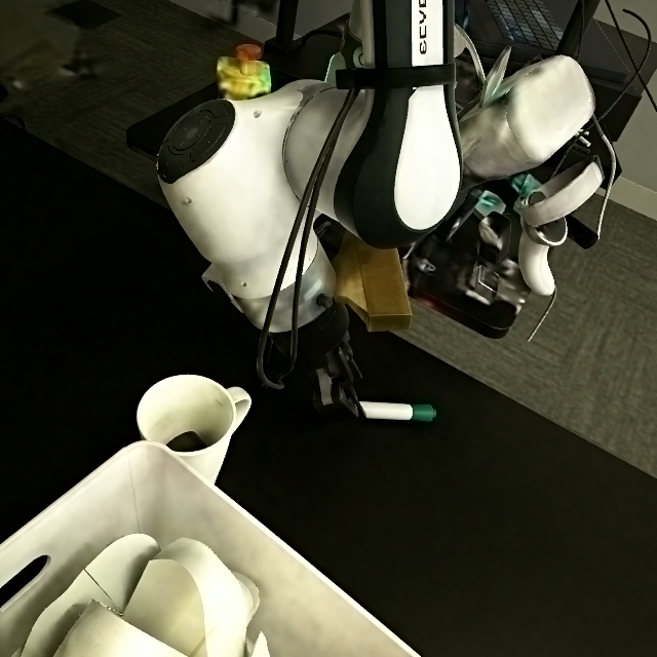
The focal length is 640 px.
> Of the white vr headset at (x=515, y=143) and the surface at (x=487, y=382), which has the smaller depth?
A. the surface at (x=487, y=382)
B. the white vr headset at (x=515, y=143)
B
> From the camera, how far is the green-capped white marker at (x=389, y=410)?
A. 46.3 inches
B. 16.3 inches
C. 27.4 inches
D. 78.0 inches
C
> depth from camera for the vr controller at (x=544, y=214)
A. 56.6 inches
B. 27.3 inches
B
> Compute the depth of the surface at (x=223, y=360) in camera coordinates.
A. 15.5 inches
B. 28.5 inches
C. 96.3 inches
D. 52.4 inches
B
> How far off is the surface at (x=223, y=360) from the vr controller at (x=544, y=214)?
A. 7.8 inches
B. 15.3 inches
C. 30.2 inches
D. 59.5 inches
B
